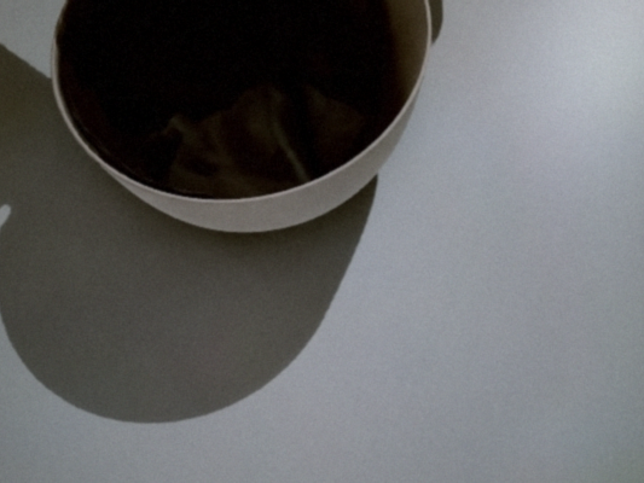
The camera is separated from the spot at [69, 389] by 0.392 meters.
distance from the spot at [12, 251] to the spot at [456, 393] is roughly 0.275 meters
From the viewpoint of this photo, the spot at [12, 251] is 0.427 meters away.
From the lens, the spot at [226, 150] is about 0.422 meters away.
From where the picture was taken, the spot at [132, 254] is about 0.420 meters away.
